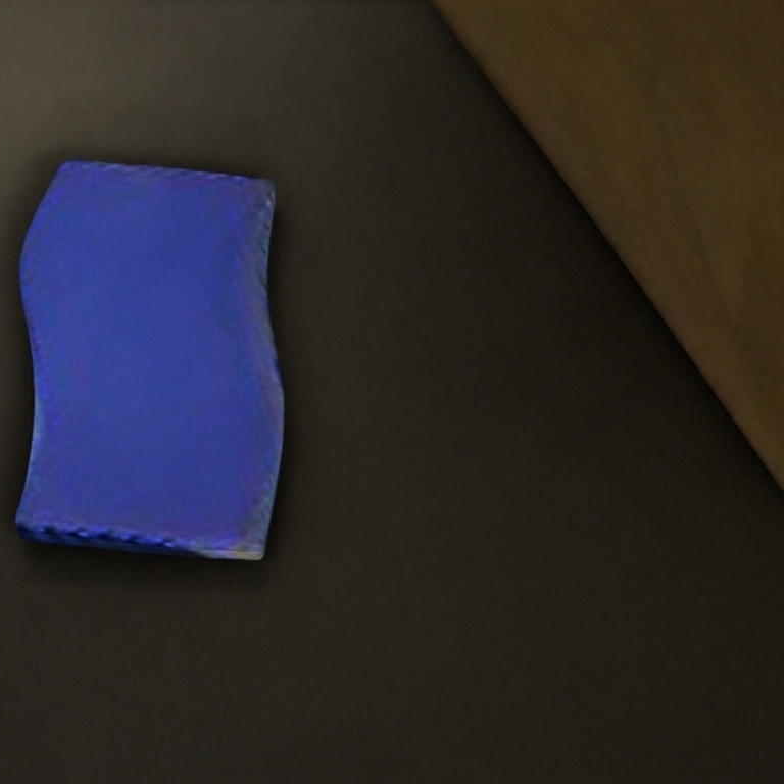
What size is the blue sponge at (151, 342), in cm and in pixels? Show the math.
True span ≈ 11.7 cm
Endpoints: (148, 553), (154, 166)
Apparent span = √((154 − 148)² + (553 − 166)²) = 387 px
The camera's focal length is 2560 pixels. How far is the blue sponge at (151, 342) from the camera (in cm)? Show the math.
Distance = focal length × true span / apparent span = 2560 × 11.7 / 387 = 77.4 cm
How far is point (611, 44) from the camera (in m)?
0.68
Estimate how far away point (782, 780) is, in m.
0.72
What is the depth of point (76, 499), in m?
0.72
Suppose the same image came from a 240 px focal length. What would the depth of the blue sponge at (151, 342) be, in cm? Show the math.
Distance = focal length × true span / apparent span = 240 × 11.7 / 387 = 7.3 cm
